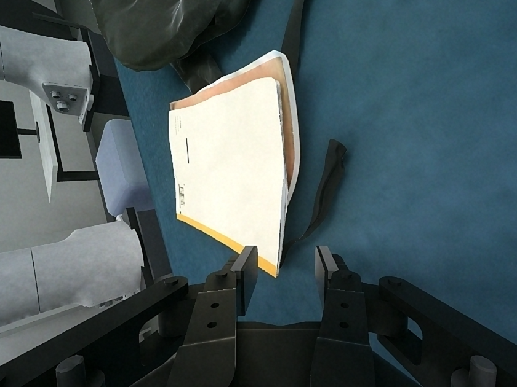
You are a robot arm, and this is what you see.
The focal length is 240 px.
Expressed in the hand's own frame, the displacement to the white paper booklet at <238, 122> is 1.6 in to the left, 3.7 in up and 2.7 in forward.
Depth-wise, along the approach, point <98, 21> lies in front of the fingers by 6.8 in.
Your fingertips get to point <195, 188> if you move the hand 4.4 in to the left, 1.2 in up and 5.8 in forward.
In my own camera frame, to point at point <98, 21> I have to go up.
